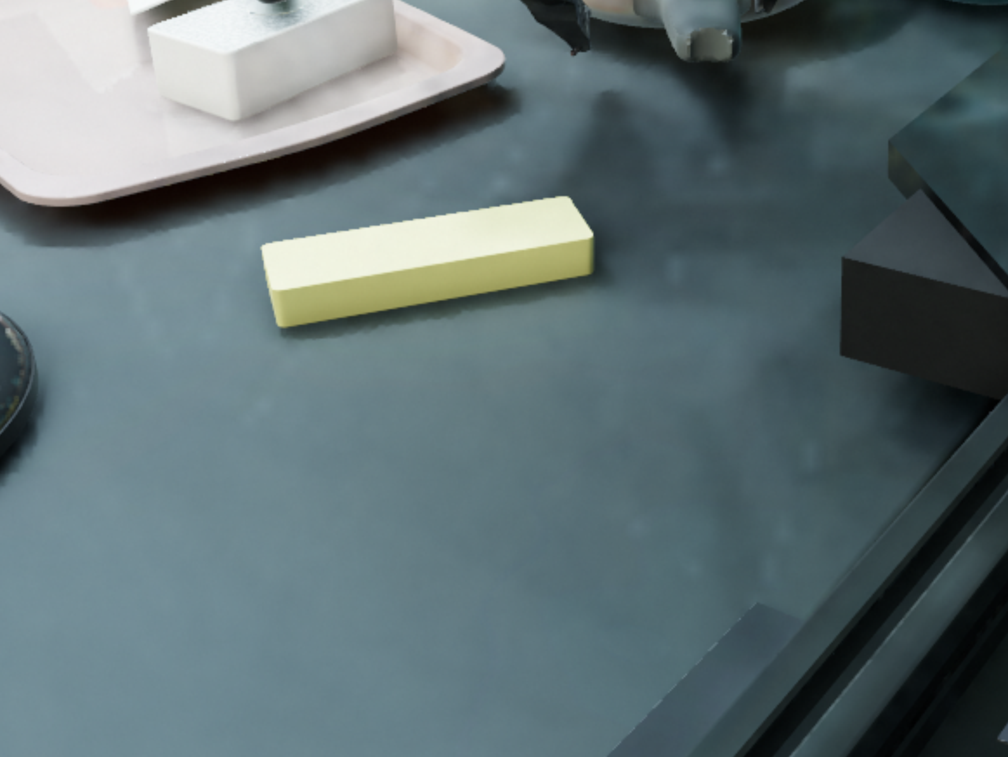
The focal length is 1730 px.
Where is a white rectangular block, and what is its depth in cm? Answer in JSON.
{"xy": [266, 44], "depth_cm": 49.9}
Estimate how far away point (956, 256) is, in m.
0.336
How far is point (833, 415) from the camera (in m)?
0.354
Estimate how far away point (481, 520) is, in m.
0.326
